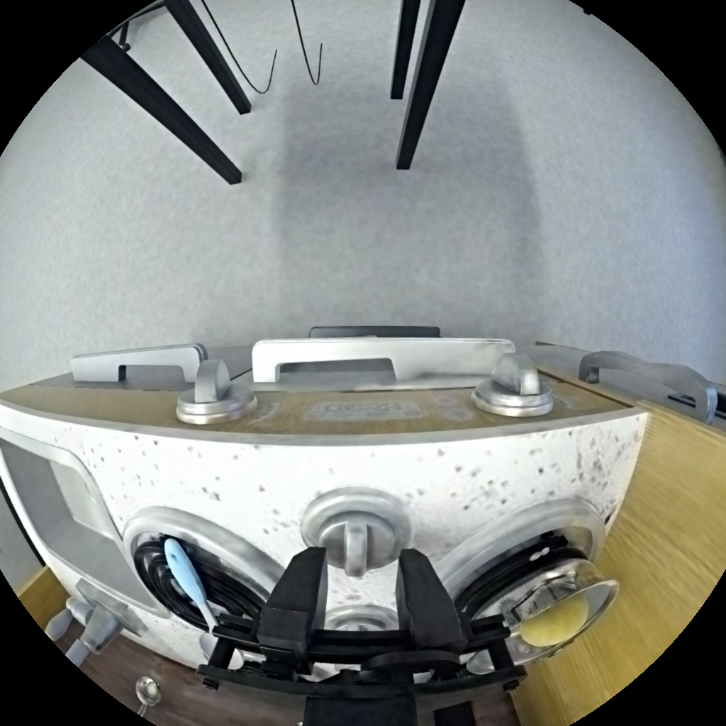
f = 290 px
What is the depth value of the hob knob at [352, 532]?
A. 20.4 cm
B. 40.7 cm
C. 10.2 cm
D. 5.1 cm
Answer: C
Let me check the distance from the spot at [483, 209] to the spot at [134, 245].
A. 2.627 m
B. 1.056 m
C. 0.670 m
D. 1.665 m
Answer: B
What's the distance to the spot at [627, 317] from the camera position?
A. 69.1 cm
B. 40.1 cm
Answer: A
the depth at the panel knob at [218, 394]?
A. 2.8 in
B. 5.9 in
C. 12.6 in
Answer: B
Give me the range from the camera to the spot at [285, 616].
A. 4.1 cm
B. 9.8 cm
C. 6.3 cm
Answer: C
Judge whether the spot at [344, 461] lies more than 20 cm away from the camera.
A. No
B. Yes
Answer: A
